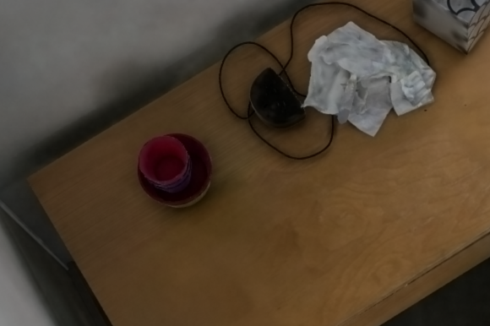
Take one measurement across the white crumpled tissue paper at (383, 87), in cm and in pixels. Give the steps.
True size ≈ 20.6 cm
Edge pixels: (307, 57), (425, 104)
Size in the image = √((425 − 307)² + (104 − 57)²) = 127 px
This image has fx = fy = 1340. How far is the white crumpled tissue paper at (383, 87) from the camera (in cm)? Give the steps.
Distance from the camera = focal length × true size ÷ size in the image = 1340 × 20.6 ÷ 127 = 217.4 cm
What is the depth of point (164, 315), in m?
2.10
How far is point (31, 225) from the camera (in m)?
2.48
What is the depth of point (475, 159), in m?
2.15
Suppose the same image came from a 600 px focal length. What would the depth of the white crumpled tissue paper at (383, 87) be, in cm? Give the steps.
Distance from the camera = focal length × true size ÷ size in the image = 600 × 20.6 ÷ 127 = 97.3 cm
